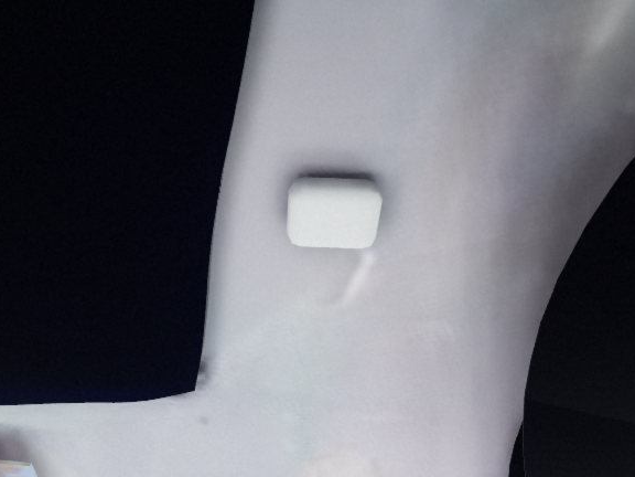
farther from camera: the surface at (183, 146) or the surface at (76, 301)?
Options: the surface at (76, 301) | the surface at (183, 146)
the surface at (76, 301)
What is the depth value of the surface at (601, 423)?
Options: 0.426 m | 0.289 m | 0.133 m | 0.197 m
0.197 m
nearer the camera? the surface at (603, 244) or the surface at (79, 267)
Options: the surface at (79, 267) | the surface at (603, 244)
the surface at (603, 244)
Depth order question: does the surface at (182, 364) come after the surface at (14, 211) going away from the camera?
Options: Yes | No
Yes
